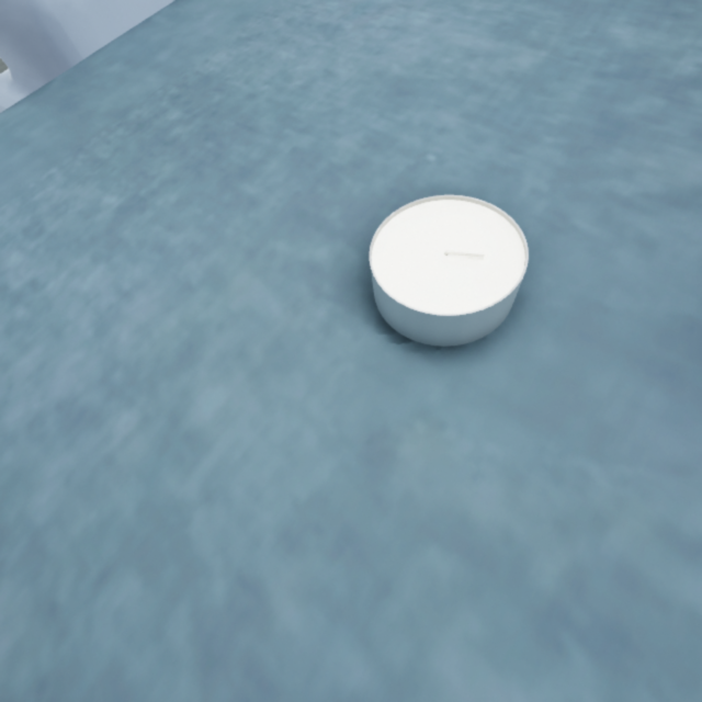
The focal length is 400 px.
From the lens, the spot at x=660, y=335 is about 10 cm away.
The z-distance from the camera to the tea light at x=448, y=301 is 9 cm.
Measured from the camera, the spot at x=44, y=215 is 15 cm away.
